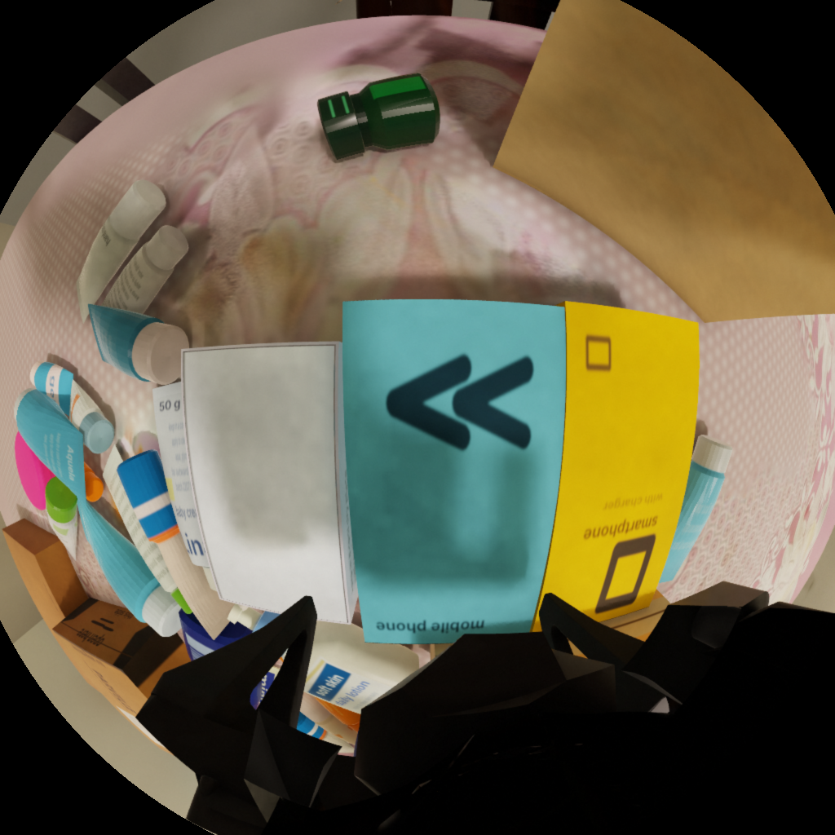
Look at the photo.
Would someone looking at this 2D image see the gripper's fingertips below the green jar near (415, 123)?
yes

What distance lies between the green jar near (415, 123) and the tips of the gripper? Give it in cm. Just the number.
24.6

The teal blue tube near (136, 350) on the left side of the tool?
yes

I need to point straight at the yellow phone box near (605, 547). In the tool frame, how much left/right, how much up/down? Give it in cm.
right: 8.9, then up: 1.2

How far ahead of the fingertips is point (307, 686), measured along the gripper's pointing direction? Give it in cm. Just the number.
2.0

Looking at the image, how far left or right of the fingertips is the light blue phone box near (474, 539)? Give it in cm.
right: 2.0

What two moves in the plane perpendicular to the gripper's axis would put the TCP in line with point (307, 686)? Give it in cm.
left: 8.6, then down: 12.5

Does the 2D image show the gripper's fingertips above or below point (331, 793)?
above

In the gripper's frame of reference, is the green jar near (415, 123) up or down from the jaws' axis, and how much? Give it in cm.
up: 23.6

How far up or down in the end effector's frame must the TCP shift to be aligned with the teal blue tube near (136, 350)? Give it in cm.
up: 11.3

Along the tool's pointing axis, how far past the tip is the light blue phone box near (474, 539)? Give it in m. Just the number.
0.021

